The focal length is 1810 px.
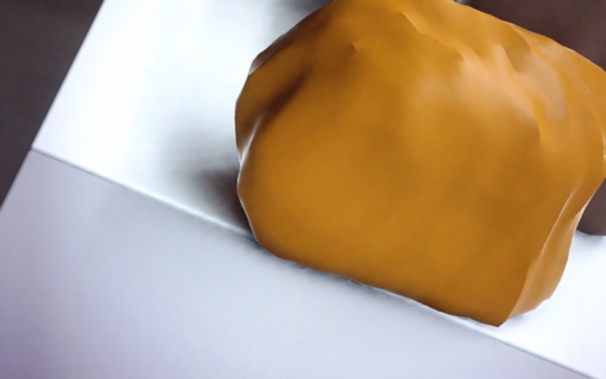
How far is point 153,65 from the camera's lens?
69.2 centimetres

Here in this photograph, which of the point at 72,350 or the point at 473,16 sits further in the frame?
the point at 473,16

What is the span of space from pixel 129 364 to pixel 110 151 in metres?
0.107

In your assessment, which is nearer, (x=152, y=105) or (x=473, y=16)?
(x=473, y=16)

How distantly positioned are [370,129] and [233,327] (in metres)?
0.079

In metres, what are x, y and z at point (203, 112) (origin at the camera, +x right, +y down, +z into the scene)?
(-0.037, -0.029, 0.680)

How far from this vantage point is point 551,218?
2.024 feet

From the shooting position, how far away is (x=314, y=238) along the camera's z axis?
616 mm

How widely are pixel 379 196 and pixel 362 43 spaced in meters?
0.052

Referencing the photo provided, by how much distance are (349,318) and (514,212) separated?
6.7 centimetres

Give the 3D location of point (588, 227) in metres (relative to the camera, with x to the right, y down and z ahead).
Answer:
(0.112, 0.015, 0.711)

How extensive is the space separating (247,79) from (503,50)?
0.289 ft

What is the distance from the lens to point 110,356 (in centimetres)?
55.8

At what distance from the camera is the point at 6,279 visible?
1.859 feet

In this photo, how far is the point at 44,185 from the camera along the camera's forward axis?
61.0 centimetres

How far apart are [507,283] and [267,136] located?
10.1cm

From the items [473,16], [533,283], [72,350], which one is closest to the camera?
[72,350]

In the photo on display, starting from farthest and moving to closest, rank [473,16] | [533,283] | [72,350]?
[533,283] → [473,16] → [72,350]

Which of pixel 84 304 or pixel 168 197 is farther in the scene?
pixel 168 197

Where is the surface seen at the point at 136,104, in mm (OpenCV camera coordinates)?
(-62, -31, 667)

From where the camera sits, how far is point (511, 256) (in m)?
0.624

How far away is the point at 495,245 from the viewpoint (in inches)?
24.40

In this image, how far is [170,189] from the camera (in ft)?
2.083
